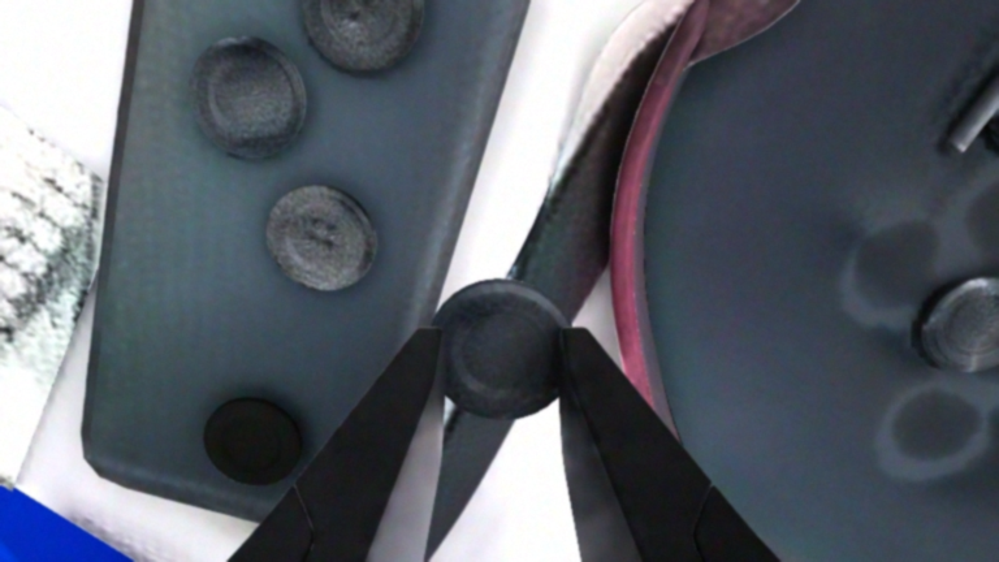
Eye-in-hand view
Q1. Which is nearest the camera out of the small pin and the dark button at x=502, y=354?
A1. The closer one is the dark button.

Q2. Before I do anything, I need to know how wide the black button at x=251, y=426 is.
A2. Roughly 2.5 centimetres.

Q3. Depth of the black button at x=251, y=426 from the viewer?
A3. 14.3 centimetres or so.

